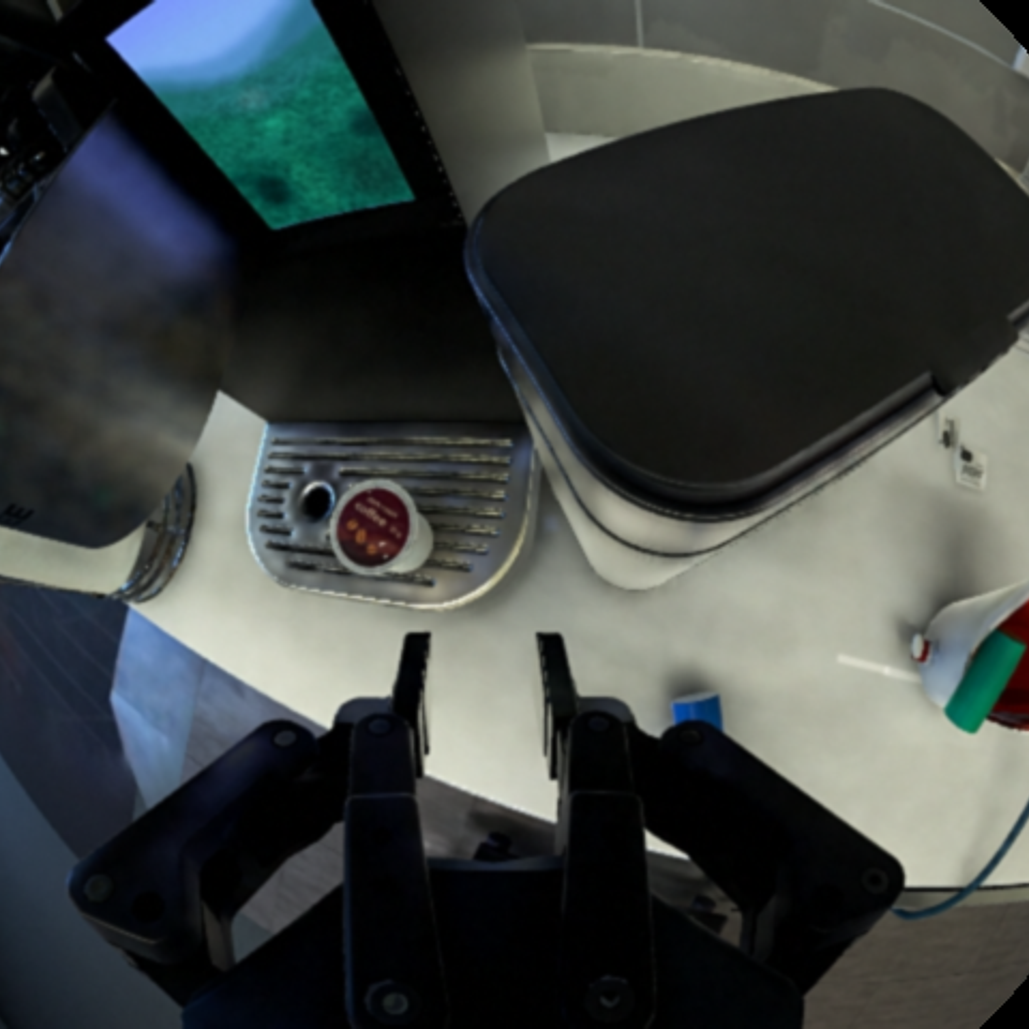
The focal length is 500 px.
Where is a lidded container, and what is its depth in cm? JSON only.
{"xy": [710, 320], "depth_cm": 10.2}
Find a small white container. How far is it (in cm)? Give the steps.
Pixel: (380, 522)
Edges: (330, 527), (430, 527)
Apparent size = 430 - 330 = 100 px
Actual size ≈ 5.5 cm
Depth = focal length * actual size / apparent size = 500 * 5.5 / 100 = 27.5 cm
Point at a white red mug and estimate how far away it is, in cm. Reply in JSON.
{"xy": [942, 672], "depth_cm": 20.3}
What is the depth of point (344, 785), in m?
0.086
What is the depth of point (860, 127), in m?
0.102
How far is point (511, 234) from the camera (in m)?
0.121
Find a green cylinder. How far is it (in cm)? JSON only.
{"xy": [970, 708], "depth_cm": 16.6}
